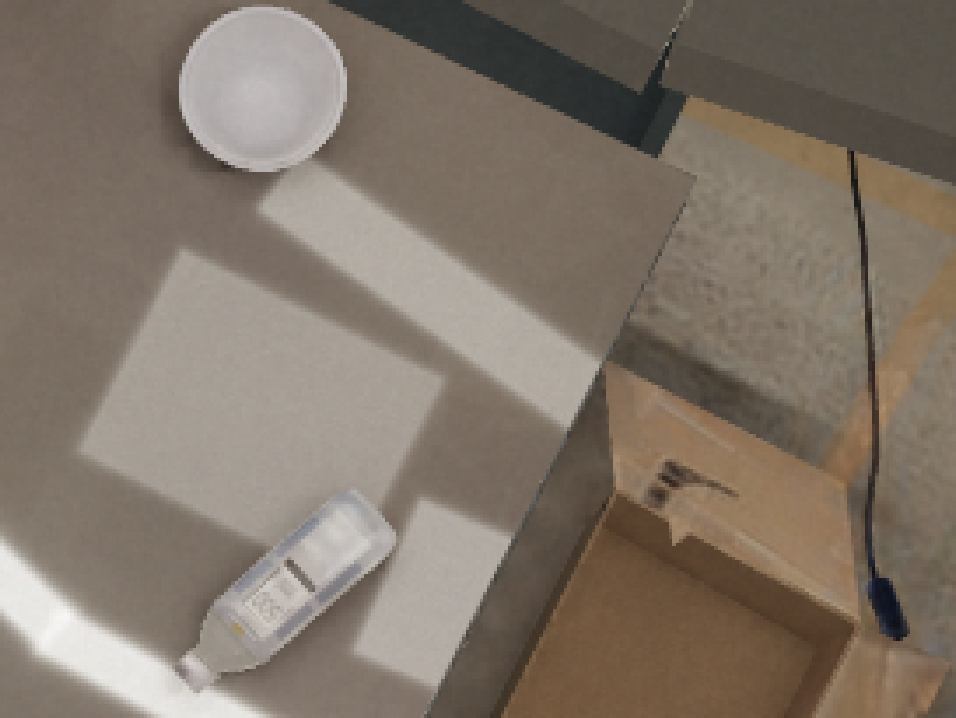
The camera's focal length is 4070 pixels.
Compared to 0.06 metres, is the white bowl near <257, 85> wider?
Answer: yes
